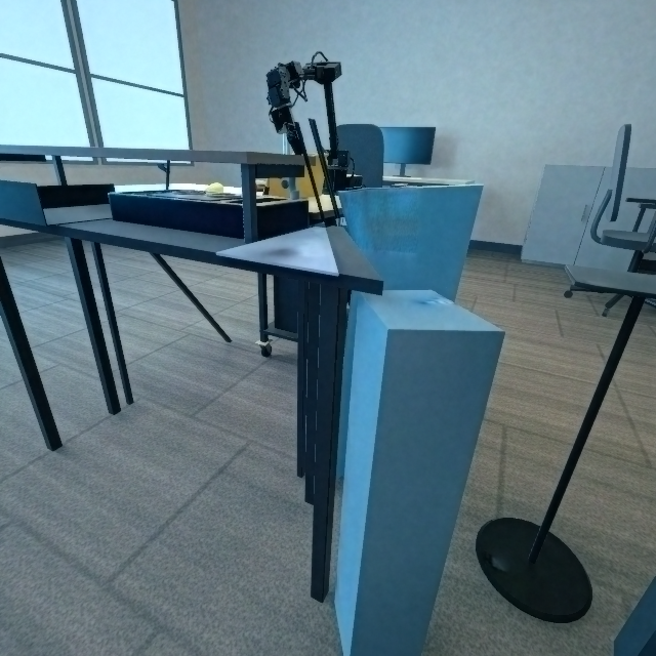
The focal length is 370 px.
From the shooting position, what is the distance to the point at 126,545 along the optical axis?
0.85 metres

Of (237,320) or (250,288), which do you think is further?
(250,288)

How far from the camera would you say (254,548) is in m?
0.86

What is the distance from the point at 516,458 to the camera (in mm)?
1164

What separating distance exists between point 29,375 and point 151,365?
1.938 ft

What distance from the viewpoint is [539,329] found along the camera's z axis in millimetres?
2130

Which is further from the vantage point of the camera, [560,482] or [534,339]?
[534,339]

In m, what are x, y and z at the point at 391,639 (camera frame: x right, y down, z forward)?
(0.104, 0.514, 0.605)

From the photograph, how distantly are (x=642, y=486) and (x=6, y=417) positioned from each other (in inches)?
79.97

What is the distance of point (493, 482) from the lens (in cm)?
107.2

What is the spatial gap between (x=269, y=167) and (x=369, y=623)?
0.74 m

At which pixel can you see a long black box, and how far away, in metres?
(145,211), 0.681 metres

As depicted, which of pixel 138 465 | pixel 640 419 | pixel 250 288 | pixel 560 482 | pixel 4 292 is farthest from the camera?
pixel 250 288

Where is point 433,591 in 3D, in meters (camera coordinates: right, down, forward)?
(0.160, 0.401, 0.557)

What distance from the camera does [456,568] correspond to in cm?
83.7

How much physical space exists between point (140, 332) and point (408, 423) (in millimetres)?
1806

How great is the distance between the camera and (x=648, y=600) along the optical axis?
63.0 cm

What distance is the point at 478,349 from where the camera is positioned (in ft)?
1.27
